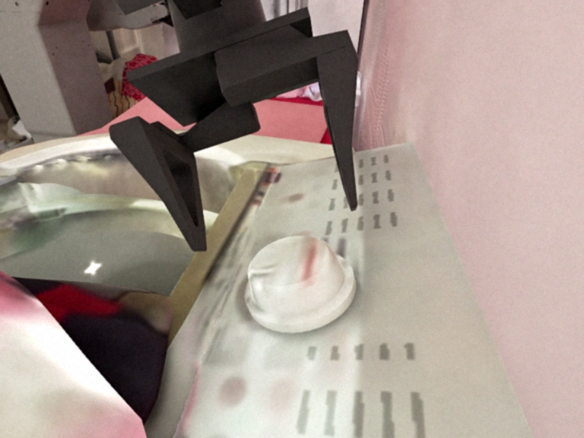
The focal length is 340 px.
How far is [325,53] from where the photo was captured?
0.553 feet

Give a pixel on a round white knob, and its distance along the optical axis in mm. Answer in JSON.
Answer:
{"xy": [275, 288], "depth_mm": 189}

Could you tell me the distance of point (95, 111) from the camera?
39.61 inches

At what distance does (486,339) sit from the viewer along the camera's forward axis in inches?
6.40

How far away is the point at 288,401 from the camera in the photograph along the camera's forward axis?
16.4cm

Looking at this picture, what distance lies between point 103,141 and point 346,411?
0.489m

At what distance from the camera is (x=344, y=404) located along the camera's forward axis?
156 millimetres

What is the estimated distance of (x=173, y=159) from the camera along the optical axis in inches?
8.22

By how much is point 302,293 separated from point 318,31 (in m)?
1.339

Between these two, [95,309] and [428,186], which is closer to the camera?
[95,309]

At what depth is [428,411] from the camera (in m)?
0.144

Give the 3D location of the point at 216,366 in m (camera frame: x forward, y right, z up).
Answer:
(0.193, -0.043, -0.084)

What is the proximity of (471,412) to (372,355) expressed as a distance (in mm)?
48

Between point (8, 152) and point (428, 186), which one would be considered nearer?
point (428, 186)

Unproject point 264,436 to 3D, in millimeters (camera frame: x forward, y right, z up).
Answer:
(154, -13, -98)

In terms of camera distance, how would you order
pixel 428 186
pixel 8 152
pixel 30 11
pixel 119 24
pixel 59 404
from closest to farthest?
pixel 59 404 < pixel 428 186 < pixel 8 152 < pixel 30 11 < pixel 119 24

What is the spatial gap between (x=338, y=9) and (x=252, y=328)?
4.397 ft

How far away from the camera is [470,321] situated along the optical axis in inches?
6.80
